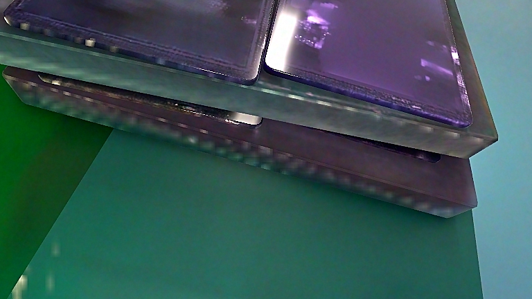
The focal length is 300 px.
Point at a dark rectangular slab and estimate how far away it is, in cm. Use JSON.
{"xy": [254, 121], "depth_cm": 23.6}
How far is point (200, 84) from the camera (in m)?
0.210
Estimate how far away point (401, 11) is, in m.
0.278
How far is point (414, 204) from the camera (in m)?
0.267
